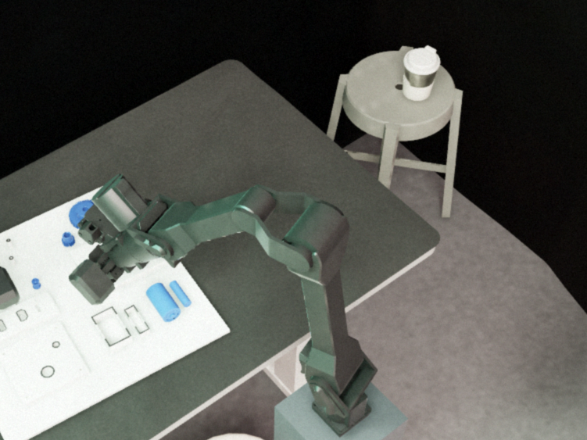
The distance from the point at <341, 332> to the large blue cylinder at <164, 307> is 1.1ft.
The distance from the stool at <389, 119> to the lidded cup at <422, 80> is 0.4ft.
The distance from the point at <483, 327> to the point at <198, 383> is 4.2ft.
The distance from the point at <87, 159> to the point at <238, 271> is 1.3ft.
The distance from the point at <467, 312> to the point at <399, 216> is 3.3ft.
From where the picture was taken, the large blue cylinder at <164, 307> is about 4.6ft away.
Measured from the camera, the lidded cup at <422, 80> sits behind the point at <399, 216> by 2.3ft.
